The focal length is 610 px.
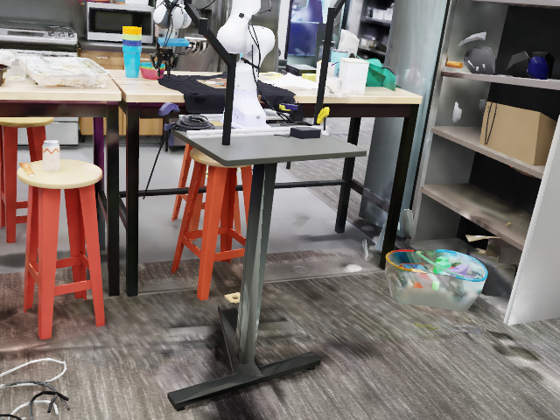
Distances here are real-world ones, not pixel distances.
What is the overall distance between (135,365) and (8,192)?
140.0cm

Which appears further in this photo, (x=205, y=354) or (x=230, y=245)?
(x=230, y=245)

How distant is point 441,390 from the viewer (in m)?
2.52

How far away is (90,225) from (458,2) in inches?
93.06

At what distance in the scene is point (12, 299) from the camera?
9.260 ft

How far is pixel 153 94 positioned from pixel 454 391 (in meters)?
1.79

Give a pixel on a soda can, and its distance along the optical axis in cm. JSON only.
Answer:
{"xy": [49, 150], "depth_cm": 242.9}

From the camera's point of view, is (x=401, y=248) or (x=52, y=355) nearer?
(x=52, y=355)

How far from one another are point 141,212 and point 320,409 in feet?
6.96

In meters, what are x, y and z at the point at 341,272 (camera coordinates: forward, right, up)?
(3.467, 0.352, -0.357)

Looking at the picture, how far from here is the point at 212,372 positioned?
2.47 metres

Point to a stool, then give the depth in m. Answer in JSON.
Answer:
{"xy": [70, 173], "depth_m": 2.469}

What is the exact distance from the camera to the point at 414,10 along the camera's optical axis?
3.59 m

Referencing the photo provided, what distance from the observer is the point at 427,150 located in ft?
12.00

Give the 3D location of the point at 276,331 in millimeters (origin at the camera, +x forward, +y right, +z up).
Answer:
(2812, -14, -561)

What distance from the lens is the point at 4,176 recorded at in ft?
10.68

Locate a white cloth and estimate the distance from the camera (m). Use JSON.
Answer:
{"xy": [282, 83], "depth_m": 3.025}

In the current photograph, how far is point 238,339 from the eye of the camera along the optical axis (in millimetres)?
2459

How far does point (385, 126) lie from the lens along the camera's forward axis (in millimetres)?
3888

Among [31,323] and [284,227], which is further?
[284,227]
